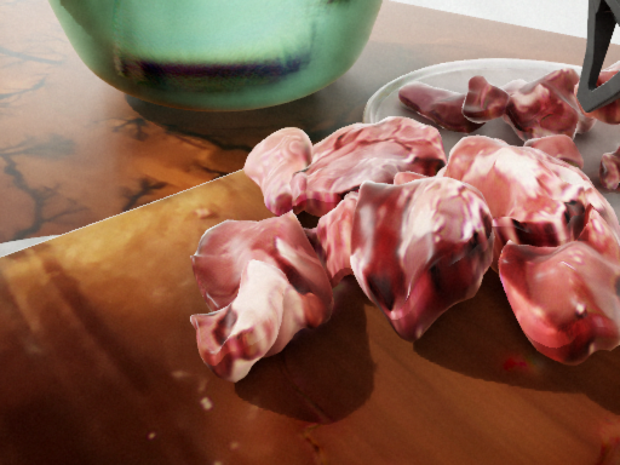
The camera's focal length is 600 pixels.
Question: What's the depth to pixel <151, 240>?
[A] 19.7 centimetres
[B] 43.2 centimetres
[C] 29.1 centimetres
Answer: C

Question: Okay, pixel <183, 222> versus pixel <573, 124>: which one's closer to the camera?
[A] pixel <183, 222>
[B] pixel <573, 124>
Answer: A

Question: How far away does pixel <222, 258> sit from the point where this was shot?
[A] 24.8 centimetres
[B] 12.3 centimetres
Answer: A

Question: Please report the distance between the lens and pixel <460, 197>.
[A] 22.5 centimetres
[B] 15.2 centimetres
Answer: A

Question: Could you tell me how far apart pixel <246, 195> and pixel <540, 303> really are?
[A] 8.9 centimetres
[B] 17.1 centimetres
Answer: B

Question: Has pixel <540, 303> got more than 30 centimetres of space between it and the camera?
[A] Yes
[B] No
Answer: B

